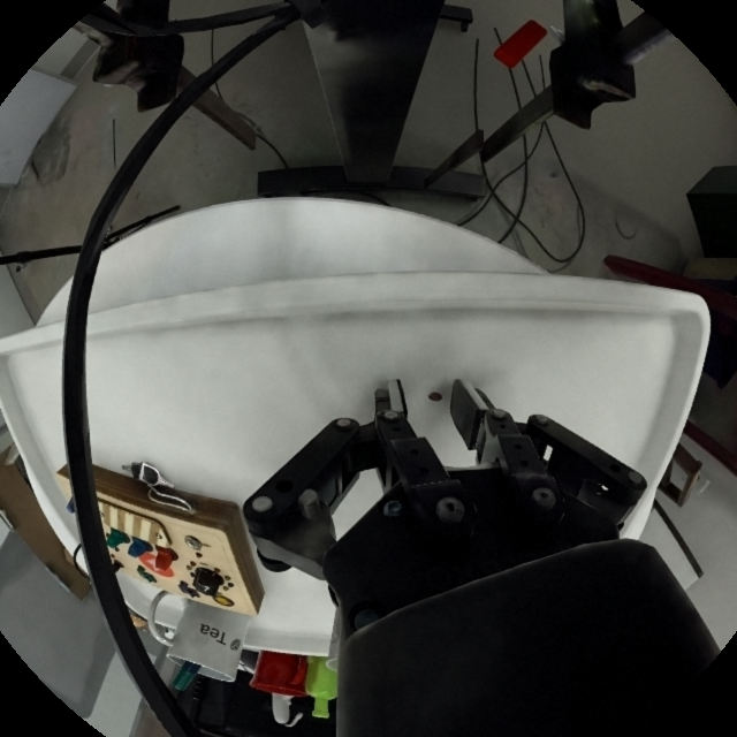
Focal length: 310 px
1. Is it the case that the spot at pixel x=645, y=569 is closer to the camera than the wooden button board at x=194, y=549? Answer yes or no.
yes
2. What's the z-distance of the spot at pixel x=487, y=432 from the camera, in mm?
114 millimeters
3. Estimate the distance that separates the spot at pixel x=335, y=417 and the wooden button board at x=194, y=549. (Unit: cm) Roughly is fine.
16 centimeters
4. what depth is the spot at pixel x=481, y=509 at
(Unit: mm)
76 millimeters
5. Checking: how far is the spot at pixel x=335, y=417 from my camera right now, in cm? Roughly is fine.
18 centimeters
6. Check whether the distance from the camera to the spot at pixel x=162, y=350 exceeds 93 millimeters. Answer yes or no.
yes
